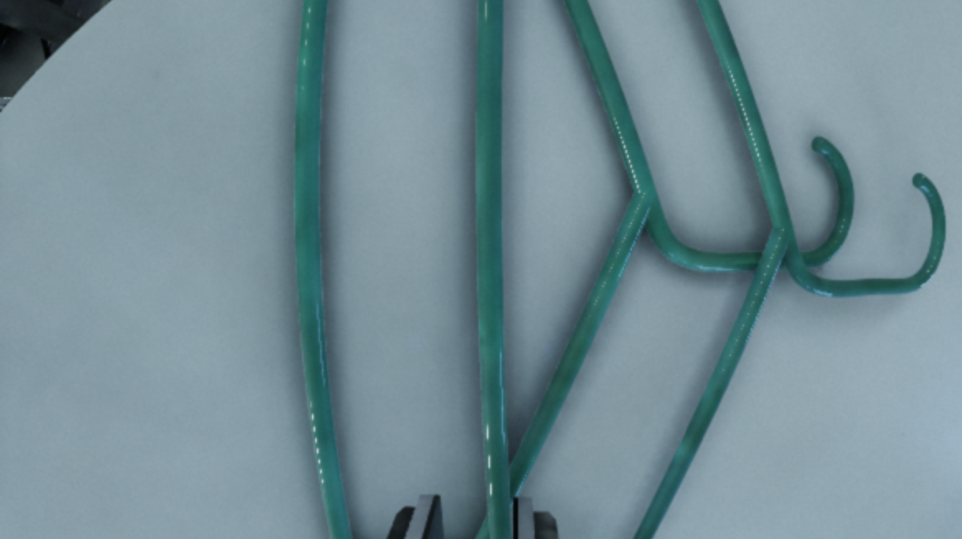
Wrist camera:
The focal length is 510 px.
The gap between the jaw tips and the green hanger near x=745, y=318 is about 12.4 cm.
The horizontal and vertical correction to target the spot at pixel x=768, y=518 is 14.7 cm right and 6.3 cm down.
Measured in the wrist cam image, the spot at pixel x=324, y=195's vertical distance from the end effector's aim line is 10.5 cm up.
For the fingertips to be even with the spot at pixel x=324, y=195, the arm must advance 2.4 cm.
